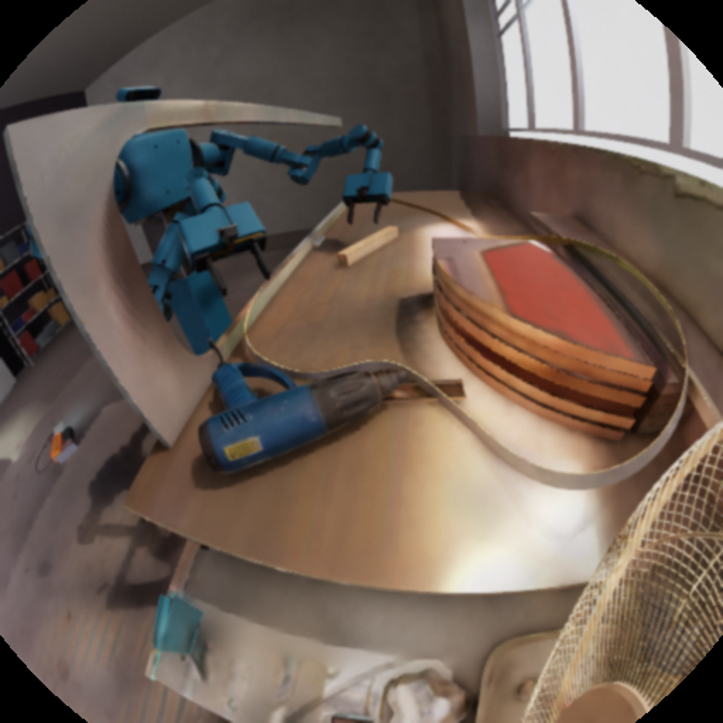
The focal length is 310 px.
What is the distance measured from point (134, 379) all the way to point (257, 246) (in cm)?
29.6

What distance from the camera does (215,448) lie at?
31.7cm

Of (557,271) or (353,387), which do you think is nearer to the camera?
(353,387)

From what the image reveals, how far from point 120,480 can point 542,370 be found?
1.893 m

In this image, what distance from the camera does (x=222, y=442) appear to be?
1.049ft

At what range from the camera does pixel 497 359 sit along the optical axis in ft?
1.270

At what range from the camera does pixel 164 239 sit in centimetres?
51.8

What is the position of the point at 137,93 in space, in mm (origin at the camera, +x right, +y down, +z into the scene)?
(-635, -759, 483)

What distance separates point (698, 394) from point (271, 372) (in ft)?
1.761

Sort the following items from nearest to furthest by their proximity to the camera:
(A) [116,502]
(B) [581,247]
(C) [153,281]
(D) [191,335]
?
(B) [581,247], (C) [153,281], (D) [191,335], (A) [116,502]

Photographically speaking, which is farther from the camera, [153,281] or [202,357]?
[153,281]

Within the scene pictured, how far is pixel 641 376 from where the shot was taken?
25.7 cm

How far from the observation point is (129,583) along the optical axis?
0.831 meters

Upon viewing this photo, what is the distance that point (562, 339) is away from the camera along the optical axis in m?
0.300

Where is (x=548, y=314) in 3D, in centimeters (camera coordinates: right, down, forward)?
(23.3, -5.9, 33.8)

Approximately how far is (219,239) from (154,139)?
1.774ft

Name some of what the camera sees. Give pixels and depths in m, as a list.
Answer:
- light brown wooden block (366,243): 0.826 m
- rounded shelf board (540,301): 0.361 m
- edge banding strip (452,408): 0.387 m
- blue heat gun (293,420): 0.341 m

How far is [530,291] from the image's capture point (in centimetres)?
38.3
